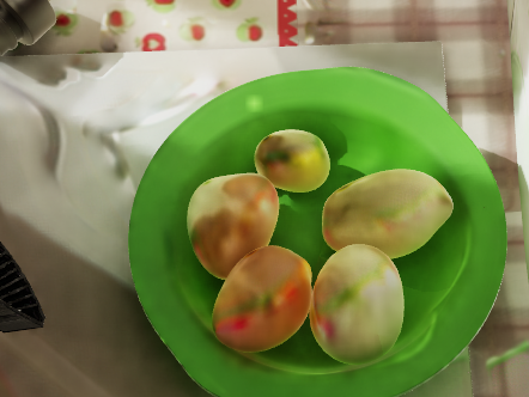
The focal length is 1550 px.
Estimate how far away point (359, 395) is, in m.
0.809
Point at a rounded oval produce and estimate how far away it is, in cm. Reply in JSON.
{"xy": [223, 230], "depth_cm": 83.5}
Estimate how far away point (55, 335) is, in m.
0.855
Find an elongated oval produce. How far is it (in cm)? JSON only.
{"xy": [405, 202], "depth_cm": 84.0}
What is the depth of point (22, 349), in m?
0.851
